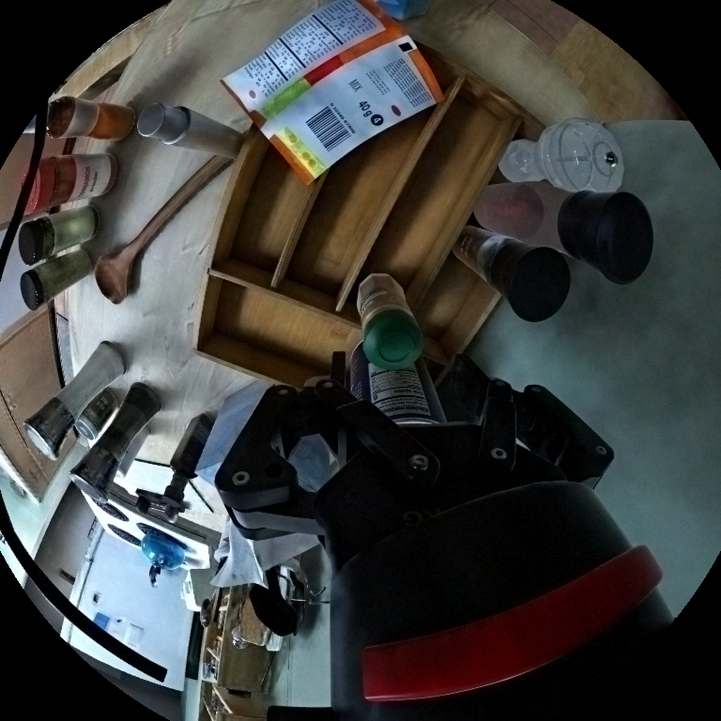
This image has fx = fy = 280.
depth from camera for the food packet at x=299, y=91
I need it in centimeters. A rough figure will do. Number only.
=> 13
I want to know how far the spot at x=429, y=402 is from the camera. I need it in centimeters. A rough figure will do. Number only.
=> 22
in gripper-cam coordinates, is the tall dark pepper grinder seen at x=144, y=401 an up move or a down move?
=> down
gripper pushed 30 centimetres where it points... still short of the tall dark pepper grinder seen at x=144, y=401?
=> No.
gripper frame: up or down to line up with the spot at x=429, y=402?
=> down
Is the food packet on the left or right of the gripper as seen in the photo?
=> left
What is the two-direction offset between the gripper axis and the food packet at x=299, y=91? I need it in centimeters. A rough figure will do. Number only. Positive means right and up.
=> -7, 19
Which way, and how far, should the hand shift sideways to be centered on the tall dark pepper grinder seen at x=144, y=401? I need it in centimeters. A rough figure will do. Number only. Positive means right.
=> -35
